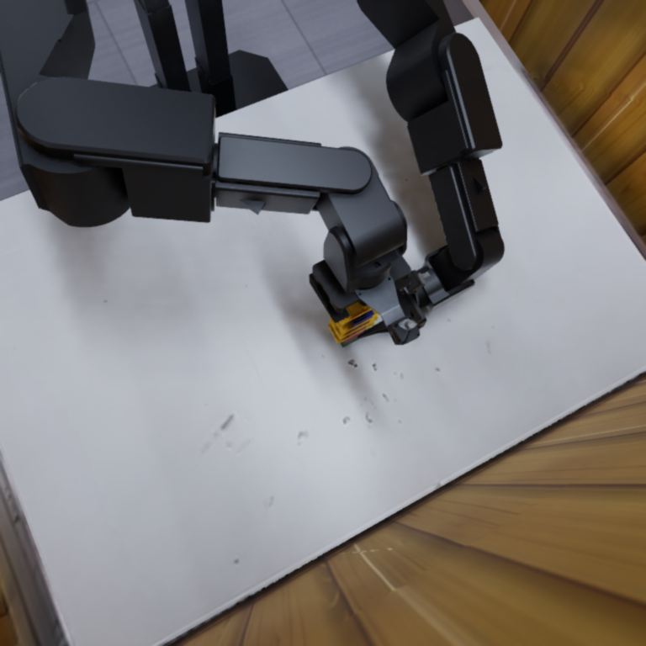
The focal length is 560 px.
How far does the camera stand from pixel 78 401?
0.850m

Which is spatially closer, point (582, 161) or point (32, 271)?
point (32, 271)

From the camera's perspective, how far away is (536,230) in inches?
38.92

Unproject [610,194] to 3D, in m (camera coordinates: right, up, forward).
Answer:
(0.545, 0.243, 1.063)

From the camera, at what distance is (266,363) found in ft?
2.912

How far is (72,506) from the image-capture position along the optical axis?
81.0cm

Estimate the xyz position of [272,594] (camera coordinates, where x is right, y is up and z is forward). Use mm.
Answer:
(-71, -376, 776)

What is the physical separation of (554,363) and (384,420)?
30.1 cm

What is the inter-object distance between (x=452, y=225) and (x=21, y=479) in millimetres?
728

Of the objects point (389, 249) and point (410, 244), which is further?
point (410, 244)

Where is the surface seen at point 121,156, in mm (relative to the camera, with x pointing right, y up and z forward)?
(-173, 142, 480)

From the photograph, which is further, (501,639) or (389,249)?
(389,249)

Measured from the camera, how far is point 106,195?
20.75 inches

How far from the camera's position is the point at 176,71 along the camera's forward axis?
1.112 m

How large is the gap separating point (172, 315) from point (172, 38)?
0.530 metres

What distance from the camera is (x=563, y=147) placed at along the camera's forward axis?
1.040 meters

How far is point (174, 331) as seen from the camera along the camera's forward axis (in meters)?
0.891

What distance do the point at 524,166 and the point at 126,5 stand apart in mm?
1630

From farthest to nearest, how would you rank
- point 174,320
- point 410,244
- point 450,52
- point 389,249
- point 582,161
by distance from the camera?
point 582,161
point 410,244
point 174,320
point 450,52
point 389,249

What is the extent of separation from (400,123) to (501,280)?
34.3cm

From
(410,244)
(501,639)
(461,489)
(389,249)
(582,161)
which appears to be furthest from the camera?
(582,161)

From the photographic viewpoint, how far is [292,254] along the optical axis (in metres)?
0.942

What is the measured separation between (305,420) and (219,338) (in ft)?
0.620
